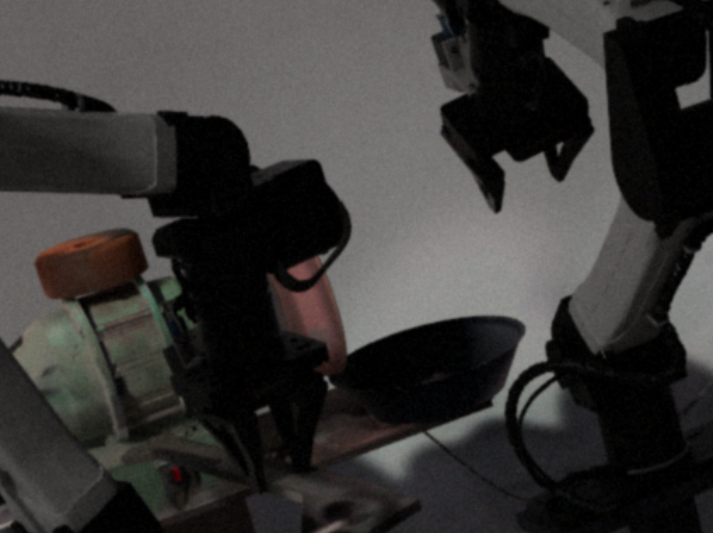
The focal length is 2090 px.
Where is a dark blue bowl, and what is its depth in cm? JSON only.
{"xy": [460, 346], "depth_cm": 204.3}
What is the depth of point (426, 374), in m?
2.041
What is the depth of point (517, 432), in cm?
157.4
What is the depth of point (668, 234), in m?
1.409
